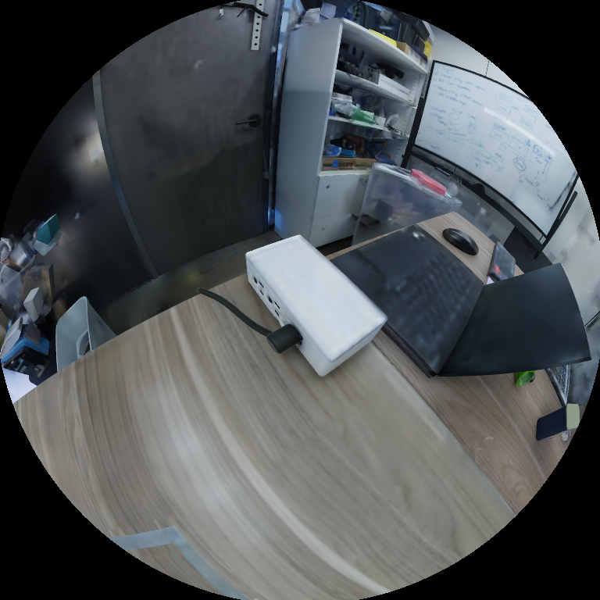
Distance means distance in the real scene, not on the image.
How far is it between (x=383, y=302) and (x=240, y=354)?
0.645 feet

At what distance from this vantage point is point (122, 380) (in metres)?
0.153

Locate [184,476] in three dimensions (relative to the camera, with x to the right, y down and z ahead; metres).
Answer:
(-0.097, 0.148, 0.114)

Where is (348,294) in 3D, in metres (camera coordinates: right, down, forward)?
(0.044, -0.005, 0.188)

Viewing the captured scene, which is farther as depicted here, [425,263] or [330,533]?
[425,263]

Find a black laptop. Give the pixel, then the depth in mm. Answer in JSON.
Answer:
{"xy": [468, 312], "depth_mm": 279}

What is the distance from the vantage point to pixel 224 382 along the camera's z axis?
0.173 m

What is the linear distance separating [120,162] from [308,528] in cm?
145.0

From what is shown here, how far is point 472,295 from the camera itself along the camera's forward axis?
0.307m

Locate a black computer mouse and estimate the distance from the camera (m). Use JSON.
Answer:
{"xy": [463, 239], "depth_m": 0.418}

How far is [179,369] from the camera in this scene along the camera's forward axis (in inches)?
6.83

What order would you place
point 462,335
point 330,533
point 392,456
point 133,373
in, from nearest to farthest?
point 330,533, point 392,456, point 133,373, point 462,335

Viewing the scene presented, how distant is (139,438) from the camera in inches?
4.86

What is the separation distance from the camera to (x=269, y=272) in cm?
19.5

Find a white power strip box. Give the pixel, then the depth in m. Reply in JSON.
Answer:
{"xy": [311, 290], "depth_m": 0.187}

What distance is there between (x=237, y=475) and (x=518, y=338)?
0.325 m

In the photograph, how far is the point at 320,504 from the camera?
0.113 m

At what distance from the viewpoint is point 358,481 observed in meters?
0.127

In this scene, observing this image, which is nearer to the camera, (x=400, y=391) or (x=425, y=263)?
(x=400, y=391)

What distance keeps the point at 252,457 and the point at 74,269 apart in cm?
158.0
